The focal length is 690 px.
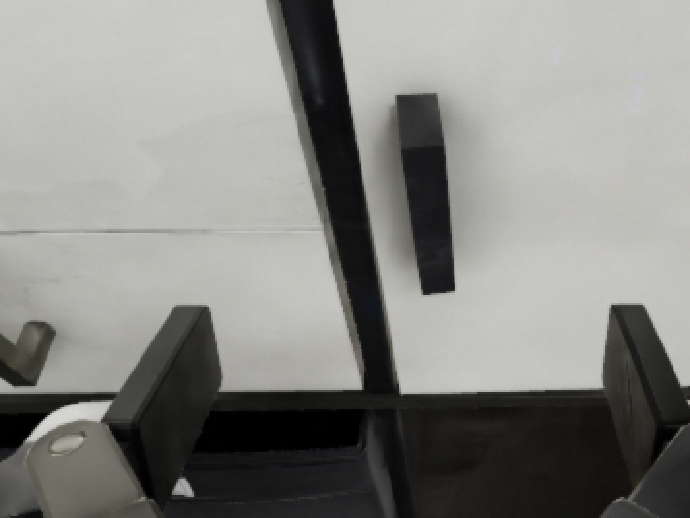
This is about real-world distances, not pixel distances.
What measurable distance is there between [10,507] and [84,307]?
0.28 m

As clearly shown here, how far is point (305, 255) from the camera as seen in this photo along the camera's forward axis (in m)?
0.33

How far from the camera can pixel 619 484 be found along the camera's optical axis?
2.360ft

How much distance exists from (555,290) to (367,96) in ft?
0.49

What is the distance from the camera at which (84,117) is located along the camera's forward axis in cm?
26.8

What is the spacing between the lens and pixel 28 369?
0.39 metres

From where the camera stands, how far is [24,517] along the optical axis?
0.11 meters

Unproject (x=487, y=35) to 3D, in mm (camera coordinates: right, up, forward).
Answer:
(47, 72, 214)

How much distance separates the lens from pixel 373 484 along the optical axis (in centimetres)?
50.1

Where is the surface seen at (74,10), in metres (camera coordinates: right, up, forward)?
(-0.083, 0.079, 0.229)

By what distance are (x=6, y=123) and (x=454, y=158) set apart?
16.5 cm

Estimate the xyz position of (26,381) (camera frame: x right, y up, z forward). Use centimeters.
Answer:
(-15.6, -5.9, 38.6)

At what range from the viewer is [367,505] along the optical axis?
21.06 inches

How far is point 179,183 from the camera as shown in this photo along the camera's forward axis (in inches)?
11.53

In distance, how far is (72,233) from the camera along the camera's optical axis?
1.085 ft
